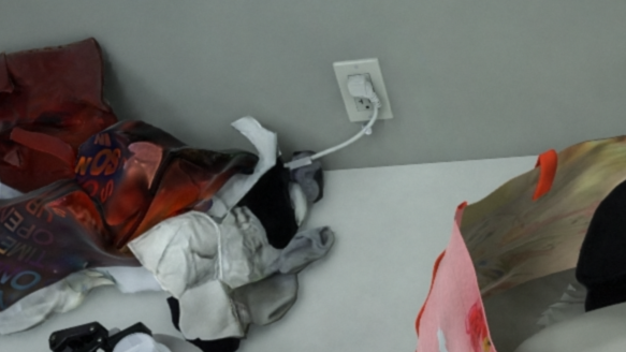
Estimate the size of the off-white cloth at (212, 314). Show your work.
True span ≈ 8.2 cm
Opposite edges: (211, 279), (213, 340)
Apparent span = √((213 - 211)² + (340 - 279)²) = 61 px
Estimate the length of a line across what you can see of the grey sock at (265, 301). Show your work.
True span ≈ 9.1 cm
Opposite edges: (235, 310), (297, 293)
Apparent span = √((297 - 235)² + (310 - 293)²) = 64 px
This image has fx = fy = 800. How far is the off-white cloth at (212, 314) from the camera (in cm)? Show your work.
Distance from the camera = focal length × true span / apparent span = 800 × 8.2 / 61 = 107.5 cm
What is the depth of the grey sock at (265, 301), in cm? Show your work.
Distance from the camera = focal length × true span / apparent span = 800 × 9.1 / 64 = 113.8 cm
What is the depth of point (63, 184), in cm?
112.7
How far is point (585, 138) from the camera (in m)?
1.229
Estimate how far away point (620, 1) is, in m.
1.055
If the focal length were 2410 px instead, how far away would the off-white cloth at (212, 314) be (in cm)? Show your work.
Distance from the camera = focal length × true span / apparent span = 2410 × 8.2 / 61 = 324.0 cm
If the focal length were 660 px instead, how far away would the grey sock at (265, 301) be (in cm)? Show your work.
Distance from the camera = focal length × true span / apparent span = 660 × 9.1 / 64 = 93.8 cm
